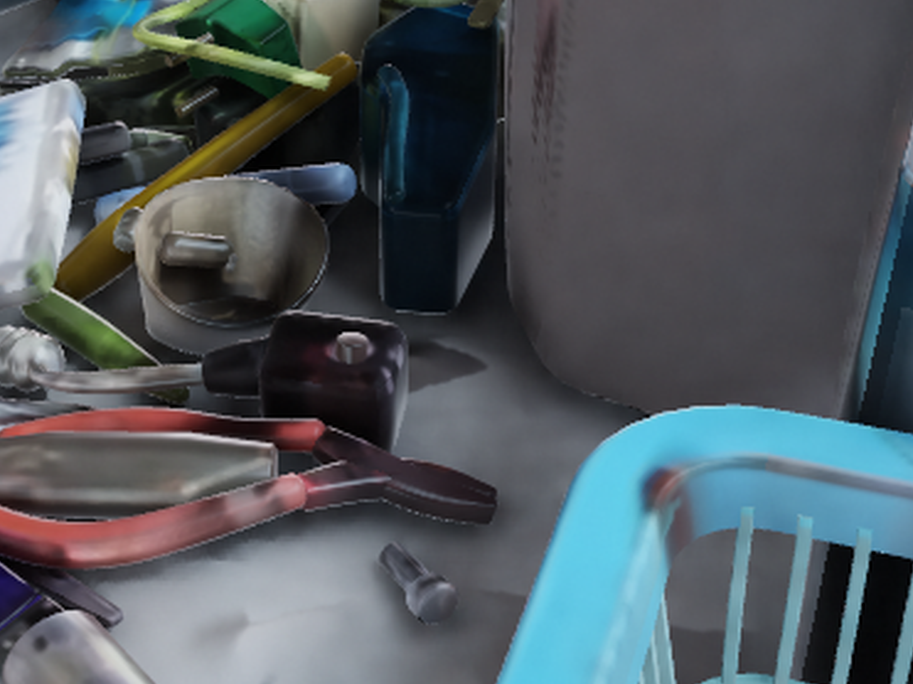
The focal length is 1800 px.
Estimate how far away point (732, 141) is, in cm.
39.0
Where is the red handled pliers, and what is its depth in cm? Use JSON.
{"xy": [417, 483], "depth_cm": 41.7}
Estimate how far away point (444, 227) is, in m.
0.468
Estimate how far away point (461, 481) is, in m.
0.421
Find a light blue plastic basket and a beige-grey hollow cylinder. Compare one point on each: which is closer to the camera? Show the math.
Light blue plastic basket: at (847, 483), depth ≈ 27.4 cm
Beige-grey hollow cylinder: at (205, 294), depth ≈ 49.3 cm
Depths: 27.4 < 49.3
Closer: light blue plastic basket
